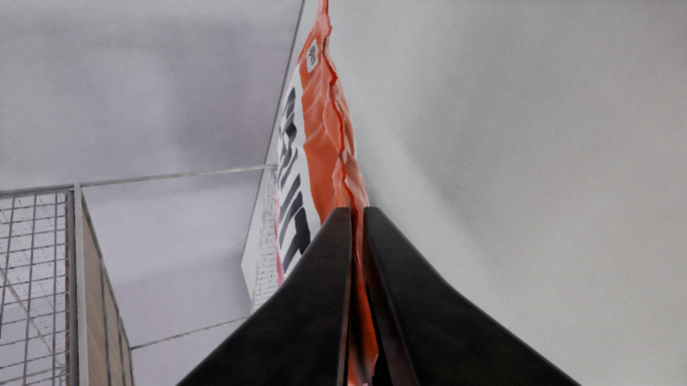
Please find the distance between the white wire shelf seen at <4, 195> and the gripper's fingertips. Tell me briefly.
About 0.340 metres straight-line.
